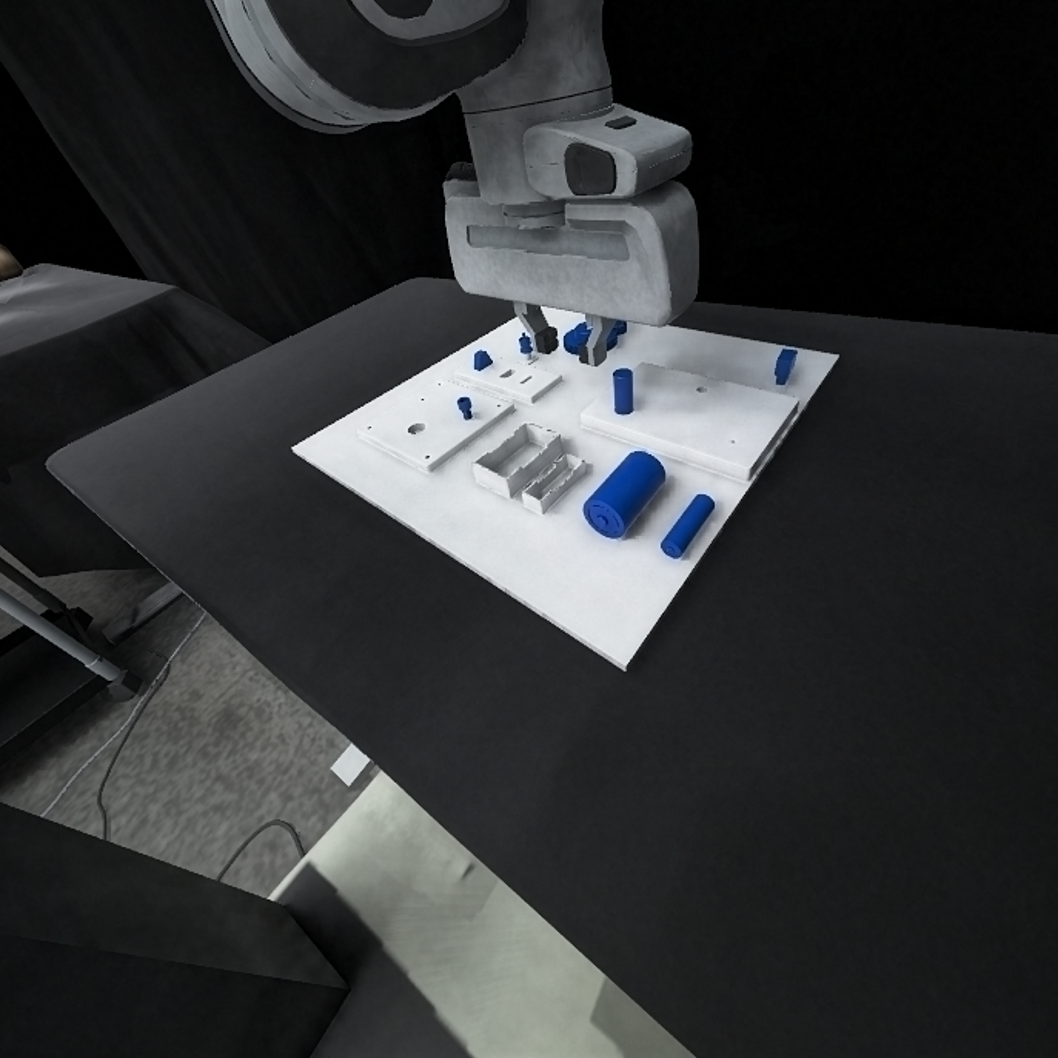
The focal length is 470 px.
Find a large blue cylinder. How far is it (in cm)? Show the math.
Pixel: (618, 501)
Endpoints: (595, 529), (654, 455)
Size in pixels = sqrt((654 - 595)^2 + (529 - 455)^2) = 95 px
Physical size: about 6.6 cm
Distance = focal length * physical size / size in pixels = 470 * 6.6 / 95 = 32.7 cm
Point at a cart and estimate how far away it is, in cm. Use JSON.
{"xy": [16, 669], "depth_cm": 119.3}
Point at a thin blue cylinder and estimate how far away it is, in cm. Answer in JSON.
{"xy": [675, 542], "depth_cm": 29.0}
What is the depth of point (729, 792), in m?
0.207
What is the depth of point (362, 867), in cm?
62.1
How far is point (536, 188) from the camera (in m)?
0.268
